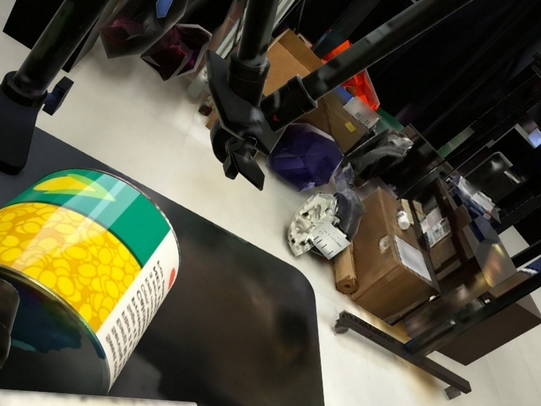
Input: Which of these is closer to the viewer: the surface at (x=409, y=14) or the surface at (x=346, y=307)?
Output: surface at (x=409, y=14)
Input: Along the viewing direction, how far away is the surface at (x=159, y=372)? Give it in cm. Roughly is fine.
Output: 21
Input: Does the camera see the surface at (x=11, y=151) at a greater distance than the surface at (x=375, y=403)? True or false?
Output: false
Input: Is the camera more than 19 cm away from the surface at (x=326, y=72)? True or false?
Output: true
